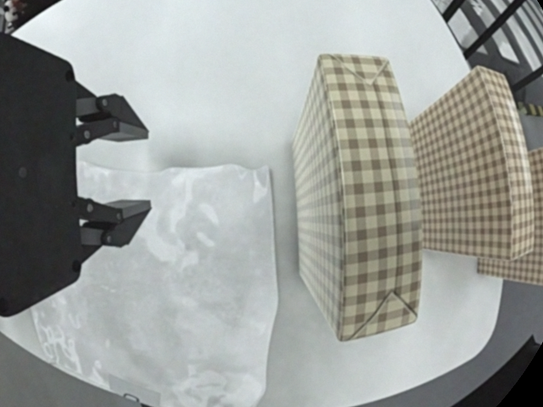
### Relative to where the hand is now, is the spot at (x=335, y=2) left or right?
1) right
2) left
1)

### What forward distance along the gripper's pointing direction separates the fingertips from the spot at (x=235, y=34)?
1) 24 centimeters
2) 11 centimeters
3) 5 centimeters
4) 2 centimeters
3)

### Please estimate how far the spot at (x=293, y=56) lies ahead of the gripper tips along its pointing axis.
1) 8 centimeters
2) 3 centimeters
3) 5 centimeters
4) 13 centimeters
3)

